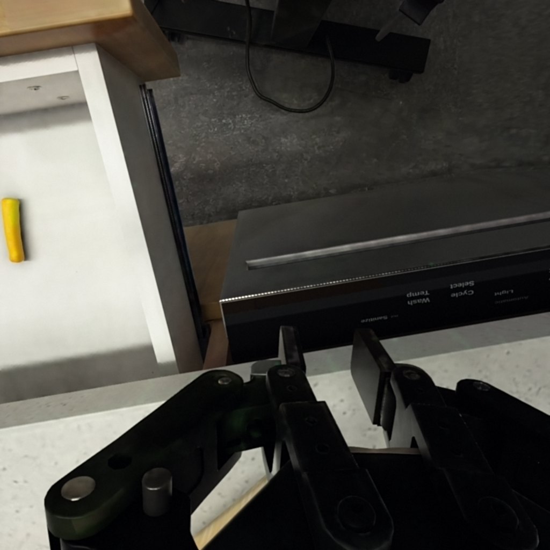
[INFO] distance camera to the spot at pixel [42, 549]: 23.1 cm
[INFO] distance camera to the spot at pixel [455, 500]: 7.2 cm
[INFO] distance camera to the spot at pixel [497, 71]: 99.2 cm
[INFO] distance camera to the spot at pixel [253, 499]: 7.9 cm
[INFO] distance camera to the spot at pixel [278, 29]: 78.1 cm
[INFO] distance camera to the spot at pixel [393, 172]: 104.5 cm
